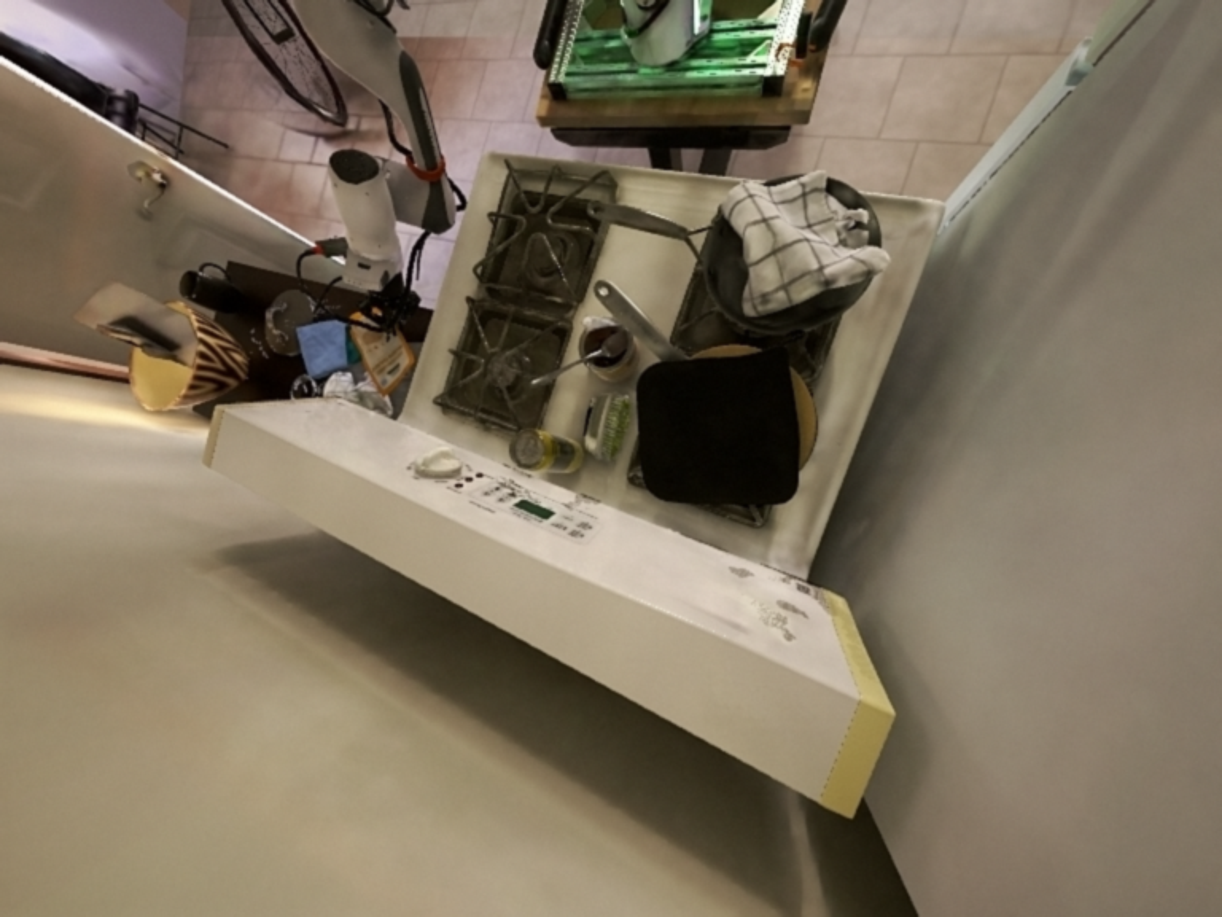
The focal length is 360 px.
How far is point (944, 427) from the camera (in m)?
0.363
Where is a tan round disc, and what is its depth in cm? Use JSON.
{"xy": [807, 435], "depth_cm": 39.9}
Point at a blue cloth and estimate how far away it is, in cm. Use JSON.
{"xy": [319, 349], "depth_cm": 98.6}
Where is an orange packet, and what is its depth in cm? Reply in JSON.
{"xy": [377, 354], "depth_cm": 87.4}
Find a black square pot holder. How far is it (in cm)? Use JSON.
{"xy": [726, 472], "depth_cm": 40.8}
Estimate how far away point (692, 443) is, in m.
0.420
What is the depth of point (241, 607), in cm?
43.9
